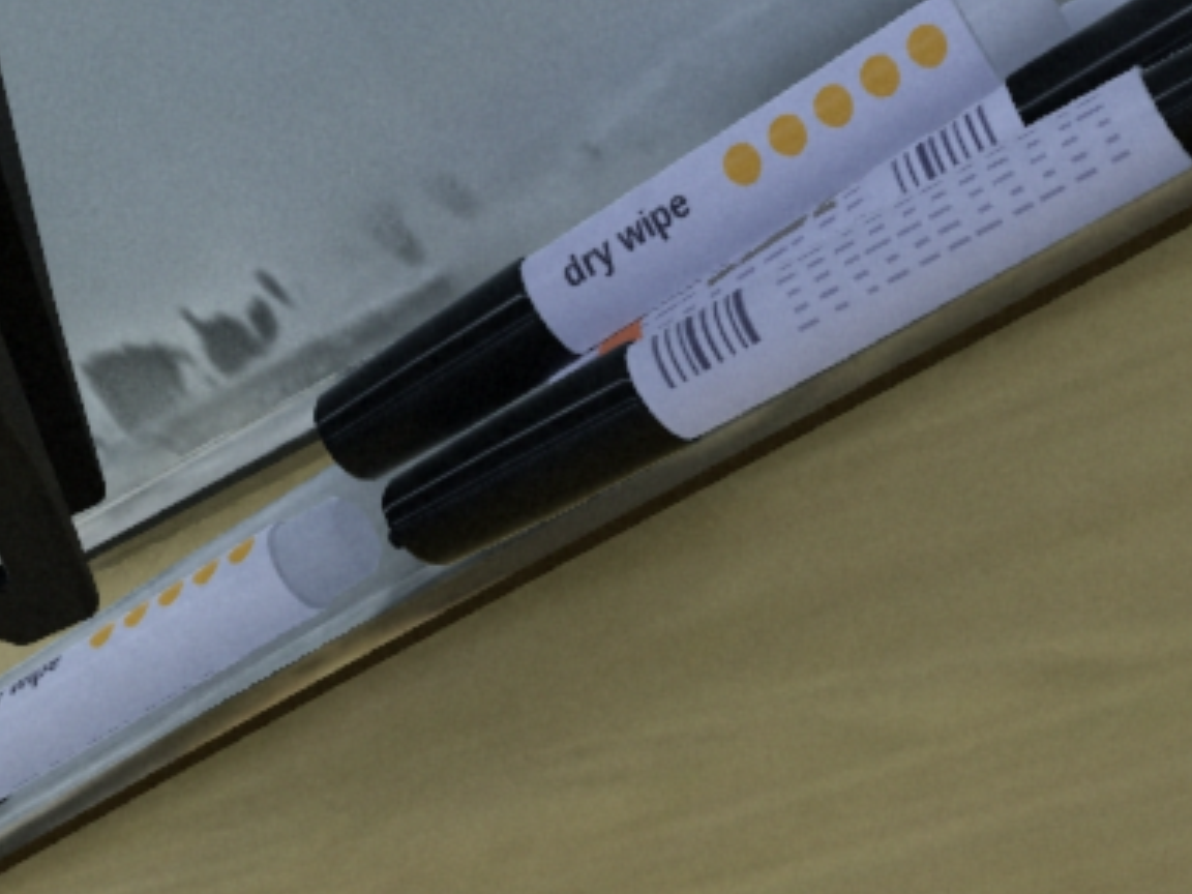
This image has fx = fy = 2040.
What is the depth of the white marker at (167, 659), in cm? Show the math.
Actual size: about 1.6 cm
Edge pixels: (136, 608), (186, 689)
Size in the image = sqrt((186 - 136)^2 + (689 - 608)^2) = 95 px
Depth = focal length * actual size / size in the image = 2040 * 1.6 / 95 = 34.4 cm
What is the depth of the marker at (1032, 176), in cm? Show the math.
Actual size: about 1.5 cm
Edge pixels: (1010, 136), (1064, 235)
Size in the image = sqrt((1064 - 1010)^2 + (235 - 136)^2) = 113 px
Depth = focal length * actual size / size in the image = 2040 * 1.5 / 113 = 27.1 cm
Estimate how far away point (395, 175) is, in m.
0.379
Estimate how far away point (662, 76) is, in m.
0.355
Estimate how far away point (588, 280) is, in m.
0.301
